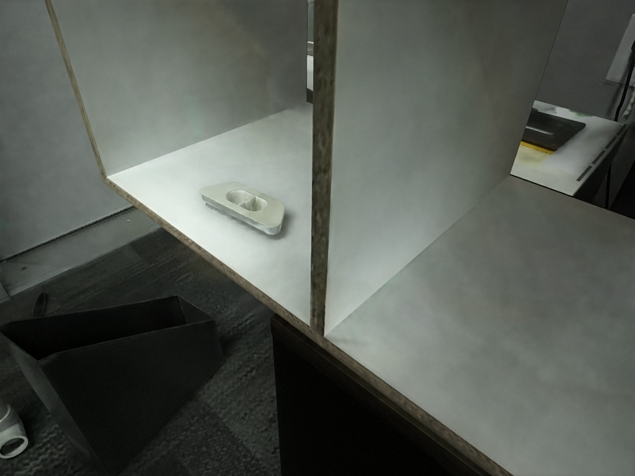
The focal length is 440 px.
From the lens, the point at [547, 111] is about 94.3 cm away.
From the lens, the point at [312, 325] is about 29.3 cm away.
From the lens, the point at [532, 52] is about 35.3 cm away.
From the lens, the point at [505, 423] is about 24.3 cm away.
